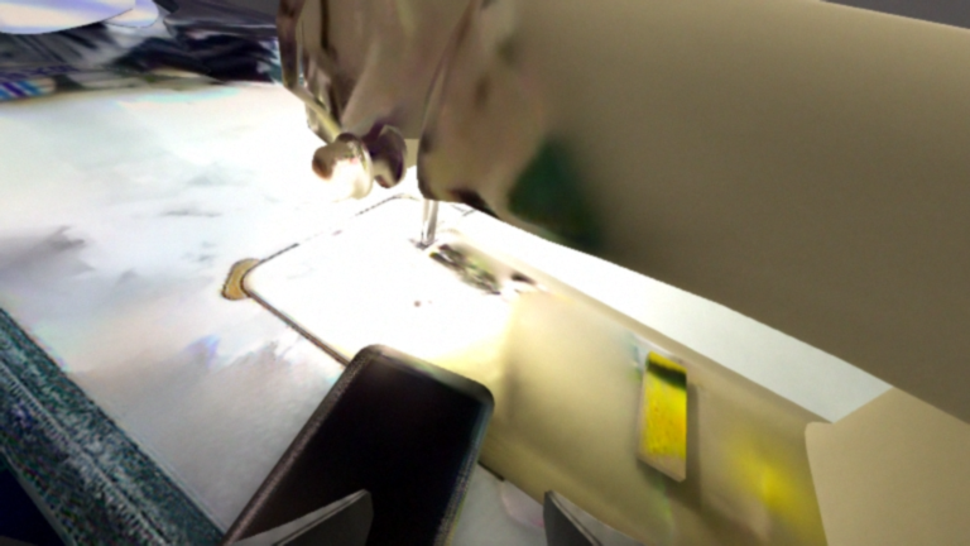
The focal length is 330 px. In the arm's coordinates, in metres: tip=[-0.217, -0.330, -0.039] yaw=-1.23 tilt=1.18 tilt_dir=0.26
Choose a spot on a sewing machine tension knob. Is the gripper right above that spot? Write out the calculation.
Sewing machine tension knob: at (347, 180)
Going straight down, the gripper lands at: (438, 537)
Error right in the picture ≈ -0.060 m
Error up in the picture ≈ 0.099 m
Picture right, in the arm's axes = (cos(yaw), sin(yaw)) = (cos(-1.23), sin(-1.23)) = (0.334, -0.942)
Picture up, in the arm's axes = (-sin(yaw), cos(yaw)) = (0.942, 0.334)
Move = error right × picture right + error up × picture up = -0.060 × (0.334, -0.942) + 0.099 × (0.942, 0.334) = (0.073, 0.090) m
Target = tip + move = (-0.217, -0.330) + (0.073, 0.090) = (-0.144, -0.240) m
Length of the move = √(0.073² + 0.090²) = 0.116 m
Lined up (within 0.02 m)? 0.116 ≥ 0.02, so no
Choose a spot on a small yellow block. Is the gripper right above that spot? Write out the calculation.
Small yellow block: at (657, 439)
Going straight down, the gripper lands at: (438, 537)
Error right in the picture ≈ 0.129 m
Error up in the picture ≈ 0.053 m
Picture right, in the arm's axes = (cos(yaw), sin(yaw)) = (cos(-1.23), sin(-1.23)) = (0.334, -0.942)
Picture up, in the arm's axes = (-sin(yaw), cos(yaw)) = (0.942, 0.334)
Move = error right × picture right + error up × picture up = 0.129 × (0.334, -0.942) + 0.053 × (0.942, 0.334) = (0.093, -0.104) m
Target = tip + move = (-0.217, -0.330) + (0.093, -0.104) = (-0.124, -0.434) m
Length of the move = √(0.093² + (-0.104)²) = 0.140 m
Lined up (within 0.02 m)? 0.140 ≥ 0.02, so no
